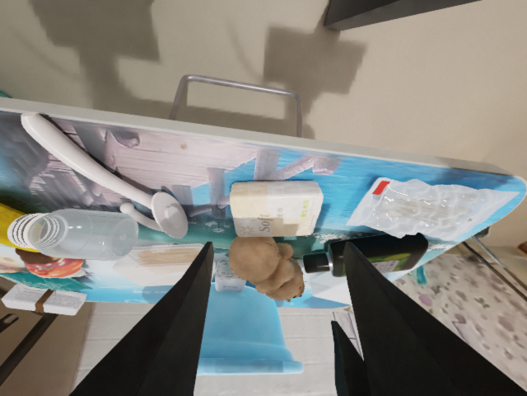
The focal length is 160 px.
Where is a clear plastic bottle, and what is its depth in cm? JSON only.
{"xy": [62, 230], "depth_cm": 11.8}
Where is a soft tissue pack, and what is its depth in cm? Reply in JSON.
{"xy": [300, 206], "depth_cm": 11.5}
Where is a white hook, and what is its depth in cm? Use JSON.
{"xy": [177, 223], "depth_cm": 13.4}
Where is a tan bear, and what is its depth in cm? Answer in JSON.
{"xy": [287, 280], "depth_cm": 15.5}
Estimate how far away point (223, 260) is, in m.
0.21
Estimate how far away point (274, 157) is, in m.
0.11
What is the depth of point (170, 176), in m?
0.12
